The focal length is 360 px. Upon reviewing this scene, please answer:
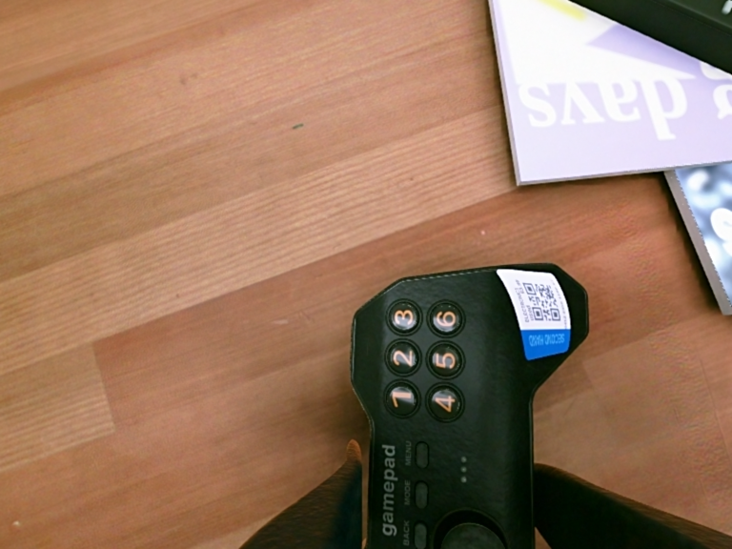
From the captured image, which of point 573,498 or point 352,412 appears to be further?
point 352,412

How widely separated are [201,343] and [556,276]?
15.6 cm

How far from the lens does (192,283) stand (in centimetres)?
17.8

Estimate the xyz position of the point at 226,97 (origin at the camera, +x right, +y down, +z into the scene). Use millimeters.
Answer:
(-73, -93, 191)

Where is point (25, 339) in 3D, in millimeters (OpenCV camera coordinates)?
(-165, 32, 176)

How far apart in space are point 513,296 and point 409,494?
73mm

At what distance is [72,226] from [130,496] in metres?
0.133

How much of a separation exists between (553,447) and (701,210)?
0.126 m

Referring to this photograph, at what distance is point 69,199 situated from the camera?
7.31 inches

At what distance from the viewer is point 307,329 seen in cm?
17.4

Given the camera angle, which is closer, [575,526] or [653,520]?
[653,520]

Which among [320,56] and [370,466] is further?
[320,56]

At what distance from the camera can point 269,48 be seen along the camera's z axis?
194 mm

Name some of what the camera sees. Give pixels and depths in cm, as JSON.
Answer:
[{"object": "magazine", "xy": [610, 82], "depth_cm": 16.9}, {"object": "black gamepad", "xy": [422, 364], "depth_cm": 12.2}]

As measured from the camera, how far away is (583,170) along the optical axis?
6.43 inches

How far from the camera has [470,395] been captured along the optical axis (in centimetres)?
11.8

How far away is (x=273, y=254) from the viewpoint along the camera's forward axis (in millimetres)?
179

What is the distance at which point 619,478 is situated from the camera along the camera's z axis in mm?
162
